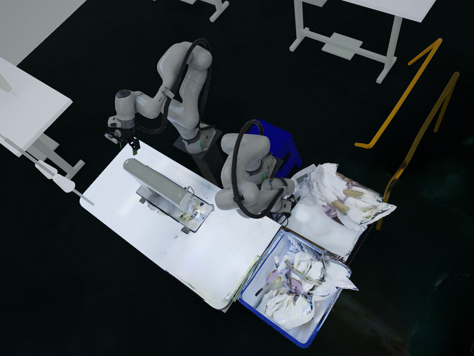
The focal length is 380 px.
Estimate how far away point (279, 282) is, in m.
2.03
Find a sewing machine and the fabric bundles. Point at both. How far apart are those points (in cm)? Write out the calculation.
Sewing machine: pixel (173, 205), depth: about 225.2 cm
Fabric bundles: pixel (352, 195), depth: about 223.0 cm
Difference in the image plane: about 106.6 cm
Depth difference = 225.2 - 223.0 = 2.2 cm
Distance = sqrt(difference in the image plane^2 + depth difference^2) = sqrt(106.6^2 + 2.2^2) = 106.6 cm
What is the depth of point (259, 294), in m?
2.02
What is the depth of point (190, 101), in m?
2.06
